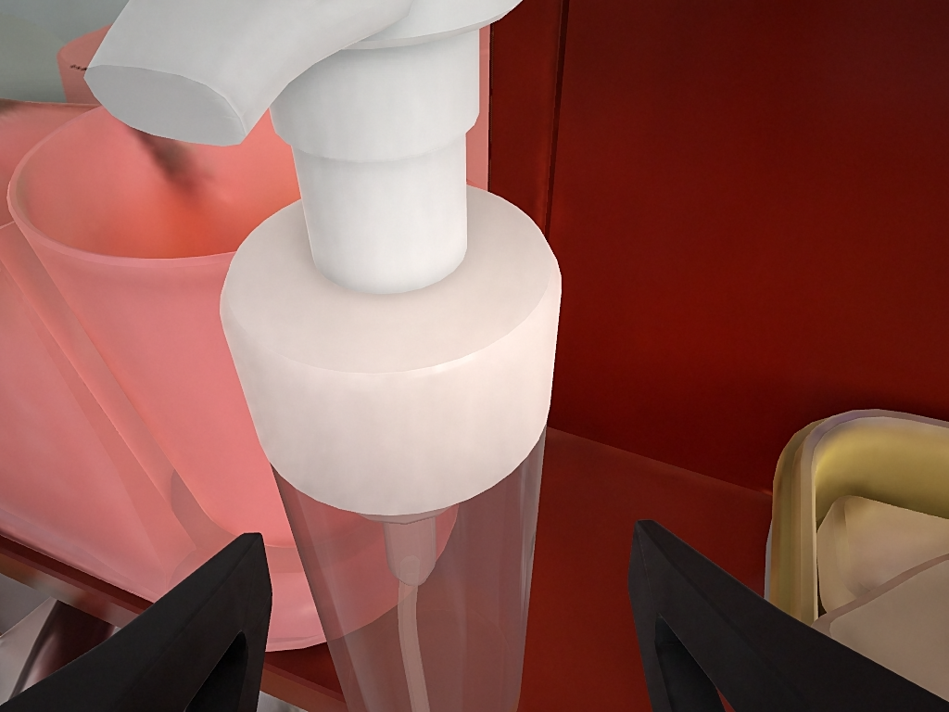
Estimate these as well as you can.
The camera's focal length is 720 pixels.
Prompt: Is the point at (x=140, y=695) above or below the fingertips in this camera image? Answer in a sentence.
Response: The point at (x=140, y=695) appears below the fingertips in the camera image.

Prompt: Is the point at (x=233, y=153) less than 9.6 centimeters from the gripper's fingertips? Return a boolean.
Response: false

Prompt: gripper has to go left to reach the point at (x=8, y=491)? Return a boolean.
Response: true

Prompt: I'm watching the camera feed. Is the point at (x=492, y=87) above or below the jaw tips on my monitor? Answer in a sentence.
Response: In the shot, the point at (x=492, y=87) is above the jaw tips.

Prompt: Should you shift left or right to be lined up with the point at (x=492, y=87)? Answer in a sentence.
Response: Relative to the gripper, the point at (x=492, y=87) is on the right.

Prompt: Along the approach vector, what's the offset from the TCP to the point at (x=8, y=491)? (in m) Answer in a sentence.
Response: The axial distance from the jaws to the point at (x=8, y=491) is 0.080 meters.

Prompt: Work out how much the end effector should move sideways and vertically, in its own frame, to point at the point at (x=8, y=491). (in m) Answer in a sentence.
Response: Aligning the claw with the point at (x=8, y=491) in the gripper frame takes 0.124 meters left and 0.045 meters down.

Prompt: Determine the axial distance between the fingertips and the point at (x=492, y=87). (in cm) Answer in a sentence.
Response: Looking down the gripper's axis, the fingertips are behind the point at (x=492, y=87) by 10.0 centimeters.

